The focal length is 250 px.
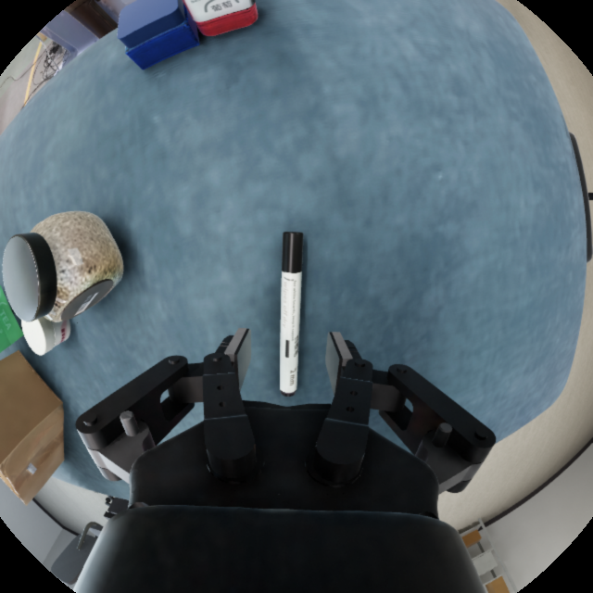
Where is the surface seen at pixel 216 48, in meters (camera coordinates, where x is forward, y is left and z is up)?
(0.152, 0.077, 0.237)

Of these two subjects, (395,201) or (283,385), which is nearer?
(395,201)

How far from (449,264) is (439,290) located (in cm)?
2.7

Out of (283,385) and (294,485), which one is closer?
(294,485)

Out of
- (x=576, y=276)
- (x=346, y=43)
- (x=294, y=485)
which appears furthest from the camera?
(x=576, y=276)

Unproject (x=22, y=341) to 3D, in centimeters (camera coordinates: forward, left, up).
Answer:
(22.5, 42.4, -7.0)

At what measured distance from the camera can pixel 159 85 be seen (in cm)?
16.0

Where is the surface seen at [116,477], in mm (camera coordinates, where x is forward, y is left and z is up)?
(56, 61, -62)

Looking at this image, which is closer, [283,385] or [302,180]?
[302,180]

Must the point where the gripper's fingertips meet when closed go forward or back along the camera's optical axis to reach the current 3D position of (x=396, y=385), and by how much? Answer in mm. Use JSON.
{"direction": "back", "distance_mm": 52}

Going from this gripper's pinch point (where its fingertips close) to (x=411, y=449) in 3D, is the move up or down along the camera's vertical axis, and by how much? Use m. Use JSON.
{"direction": "down", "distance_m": 0.031}

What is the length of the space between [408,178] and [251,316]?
182mm

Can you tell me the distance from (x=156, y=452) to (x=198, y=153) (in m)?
0.213

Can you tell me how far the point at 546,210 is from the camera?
191 mm

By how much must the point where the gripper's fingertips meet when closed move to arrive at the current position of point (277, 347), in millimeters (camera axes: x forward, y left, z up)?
(76, 12, -15)

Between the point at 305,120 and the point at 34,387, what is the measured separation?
1.604 ft

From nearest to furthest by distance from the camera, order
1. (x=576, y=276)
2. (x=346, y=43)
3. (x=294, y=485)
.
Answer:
(x=294, y=485), (x=346, y=43), (x=576, y=276)

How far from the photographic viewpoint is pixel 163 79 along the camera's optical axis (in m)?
0.158

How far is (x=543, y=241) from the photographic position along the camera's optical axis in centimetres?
20.0

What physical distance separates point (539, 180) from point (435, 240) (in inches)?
7.49

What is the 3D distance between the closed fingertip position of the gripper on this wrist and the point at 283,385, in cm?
8.4

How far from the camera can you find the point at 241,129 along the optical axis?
17.7cm

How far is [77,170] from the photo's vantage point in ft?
0.576

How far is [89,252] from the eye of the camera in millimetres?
143

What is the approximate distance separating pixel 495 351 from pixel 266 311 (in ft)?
0.875

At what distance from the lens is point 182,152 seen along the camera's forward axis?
0.180m

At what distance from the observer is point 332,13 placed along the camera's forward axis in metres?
0.141
